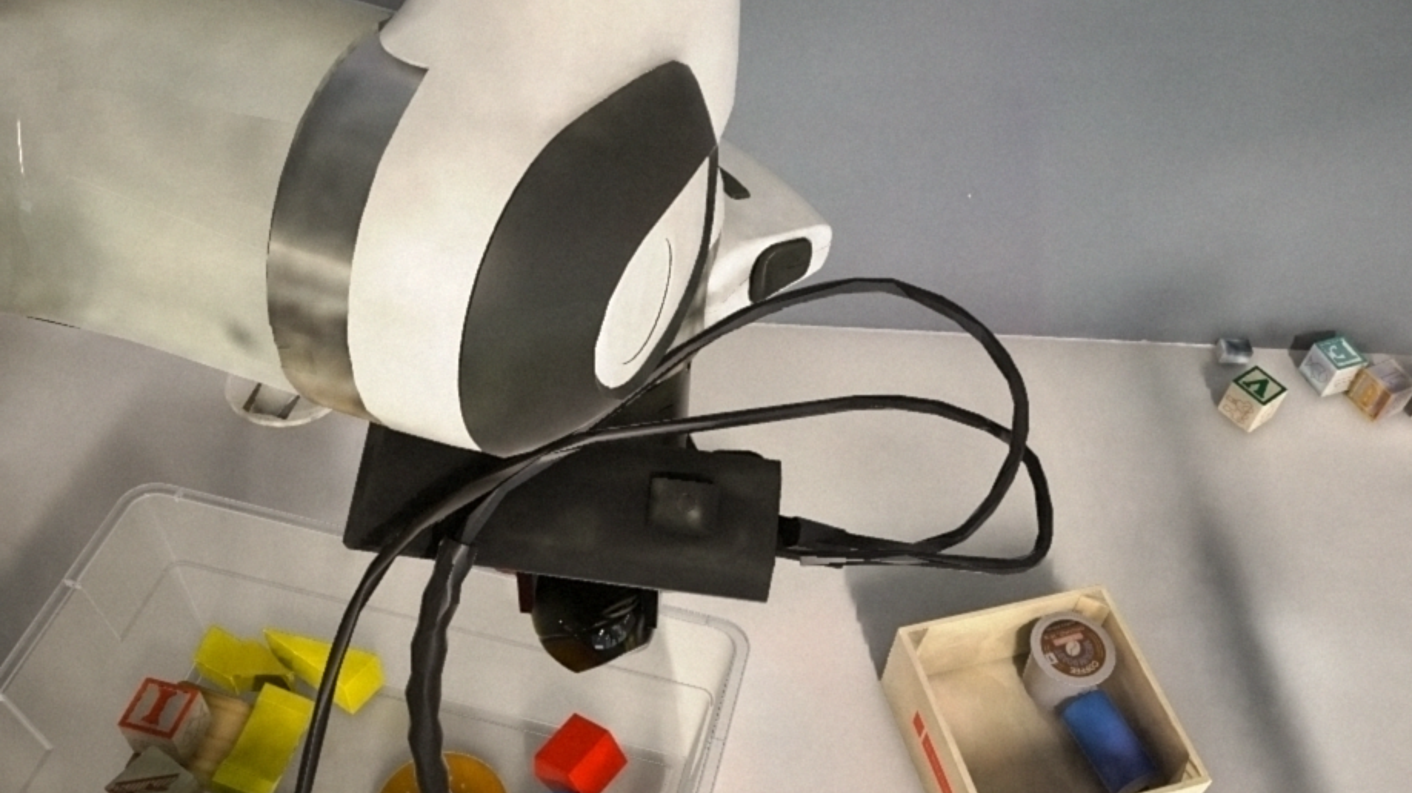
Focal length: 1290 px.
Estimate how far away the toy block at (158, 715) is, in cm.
66.2
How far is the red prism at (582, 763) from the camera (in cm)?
68.0
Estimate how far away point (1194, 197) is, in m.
0.880
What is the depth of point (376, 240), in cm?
26.8
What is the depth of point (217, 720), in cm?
69.9
